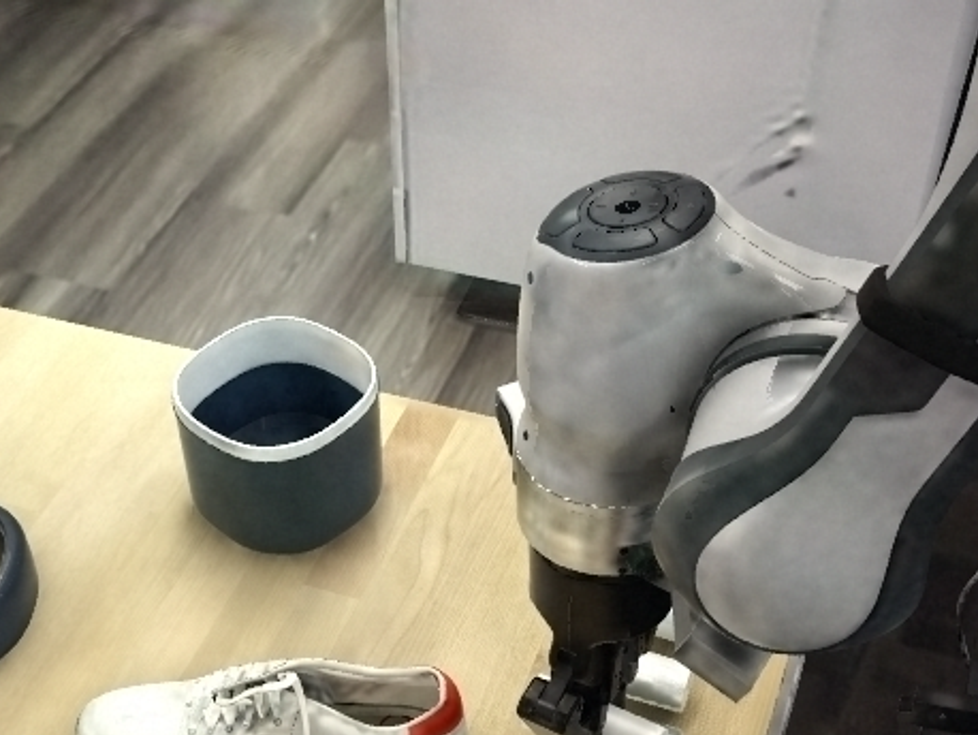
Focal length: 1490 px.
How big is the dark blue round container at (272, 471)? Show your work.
Actual span ≈ 17.5 cm
Edges: (273, 316), (283, 555)
Apparent span = √((283 - 273)² + (555 - 316)²) = 239 px
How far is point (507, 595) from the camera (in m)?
1.013
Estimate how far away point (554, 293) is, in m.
0.606
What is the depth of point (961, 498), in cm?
220.8
